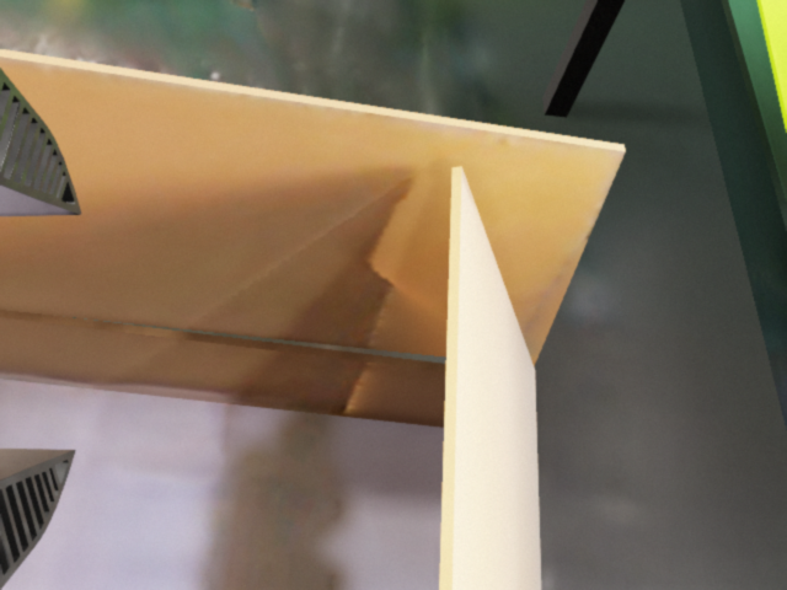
**Question:** What's the distance between the gripper's fingertips and the surface at (x=376, y=467)?
(a) 14.1 inches (b) 28.5 inches
**Answer:** a

**Question:** Looking at the wrist feed, should the fingers be moved up or down to point at the surface at (x=171, y=503)?
(a) up (b) down
**Answer:** b

**Question:** How far should the end effector advance along its axis to be level with the surface at (x=171, y=503)?
(a) 11.9 inches (b) 17.4 inches
**Answer:** a

